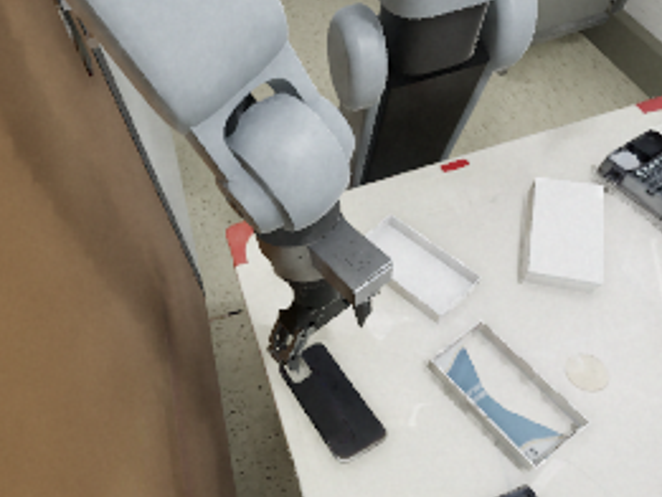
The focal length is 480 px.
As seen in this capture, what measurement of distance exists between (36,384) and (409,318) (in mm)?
497

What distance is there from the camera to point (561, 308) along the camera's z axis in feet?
2.36

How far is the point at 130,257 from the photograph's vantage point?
71.6 cm

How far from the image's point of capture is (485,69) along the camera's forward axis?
84.7cm

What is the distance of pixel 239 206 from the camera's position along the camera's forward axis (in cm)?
33.9

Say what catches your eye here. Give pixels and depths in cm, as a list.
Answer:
- open white box (417, 280): 73.2 cm
- black phone case (346, 424): 59.5 cm

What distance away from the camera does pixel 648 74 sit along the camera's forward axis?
81.75 inches

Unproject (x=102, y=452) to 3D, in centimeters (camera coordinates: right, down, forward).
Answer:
(-23.9, 20.9, 41.8)

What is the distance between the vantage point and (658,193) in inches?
30.71

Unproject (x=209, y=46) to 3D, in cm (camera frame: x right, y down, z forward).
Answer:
(-7.9, -11.2, 28.5)

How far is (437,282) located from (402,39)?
0.35m

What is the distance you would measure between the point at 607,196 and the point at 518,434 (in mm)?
404

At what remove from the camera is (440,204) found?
0.82m

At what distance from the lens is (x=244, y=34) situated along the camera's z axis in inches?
11.61
